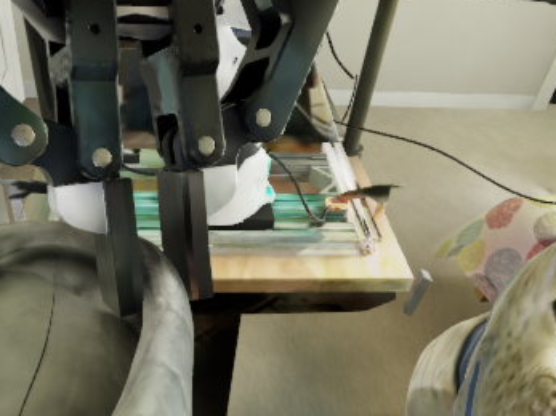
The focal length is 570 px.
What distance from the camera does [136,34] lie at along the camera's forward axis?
163 millimetres

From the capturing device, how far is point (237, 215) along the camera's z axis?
0.85 metres

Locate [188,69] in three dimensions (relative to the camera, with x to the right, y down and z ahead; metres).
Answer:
(-0.025, -0.036, 0.149)

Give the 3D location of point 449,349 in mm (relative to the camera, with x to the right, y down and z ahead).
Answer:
(65, 55, 227)

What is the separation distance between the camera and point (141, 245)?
16.7cm

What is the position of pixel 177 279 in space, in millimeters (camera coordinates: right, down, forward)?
(-30, 20, 160)

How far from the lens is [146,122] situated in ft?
3.45

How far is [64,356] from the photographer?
0.496 feet

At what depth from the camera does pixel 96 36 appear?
5.30 inches

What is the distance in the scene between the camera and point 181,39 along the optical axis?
0.15m

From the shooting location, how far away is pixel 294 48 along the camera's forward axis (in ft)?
0.55

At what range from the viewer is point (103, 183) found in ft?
0.48
